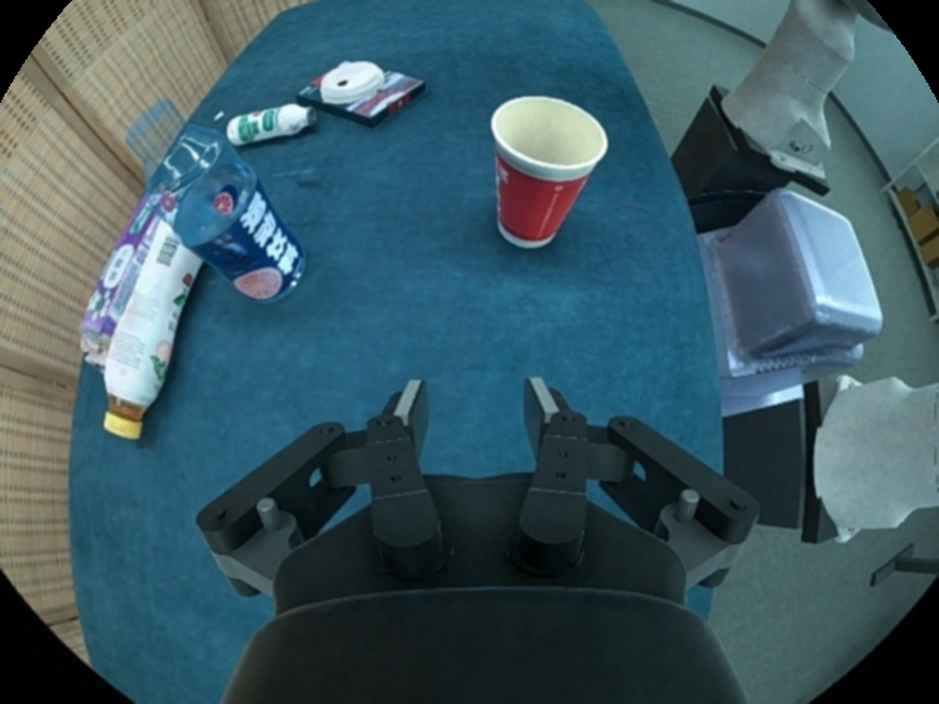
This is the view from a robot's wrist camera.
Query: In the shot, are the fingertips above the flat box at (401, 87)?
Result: No.
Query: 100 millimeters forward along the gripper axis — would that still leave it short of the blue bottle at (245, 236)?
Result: no
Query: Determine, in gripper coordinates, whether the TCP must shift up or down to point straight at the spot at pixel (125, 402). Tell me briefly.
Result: You'd move down.
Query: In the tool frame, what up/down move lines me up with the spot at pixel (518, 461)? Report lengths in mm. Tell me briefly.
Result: Go 86 millimeters down.
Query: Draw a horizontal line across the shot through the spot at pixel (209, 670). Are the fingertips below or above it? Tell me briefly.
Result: The fingertips appear above the spot at pixel (209, 670) in the shot.
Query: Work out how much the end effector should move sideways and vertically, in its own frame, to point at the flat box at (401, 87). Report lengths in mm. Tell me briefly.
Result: Go 88 millimeters to the left and 273 millimeters up.
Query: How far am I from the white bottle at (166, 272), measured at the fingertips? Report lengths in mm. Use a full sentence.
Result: The white bottle at (166, 272) lies roughly 308 millimeters from the fingertips.
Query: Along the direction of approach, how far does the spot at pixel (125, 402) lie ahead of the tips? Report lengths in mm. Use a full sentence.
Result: For the fingertips to be even with the spot at pixel (125, 402), the arm must advance 52 millimeters.
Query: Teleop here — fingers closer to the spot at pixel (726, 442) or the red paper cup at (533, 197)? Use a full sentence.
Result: Of the red paper cup at (533, 197) and the spot at pixel (726, 442), the fingertips are closer to the red paper cup at (533, 197).
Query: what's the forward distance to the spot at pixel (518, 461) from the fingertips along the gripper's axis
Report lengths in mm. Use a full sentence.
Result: The remaining forward travel before the fingers are even with the spot at pixel (518, 461) is 84 millimeters.
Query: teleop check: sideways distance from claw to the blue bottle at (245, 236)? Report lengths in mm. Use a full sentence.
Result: In the left-right direction, the blue bottle at (245, 236) is displaced from the claw by 153 millimeters to the left.
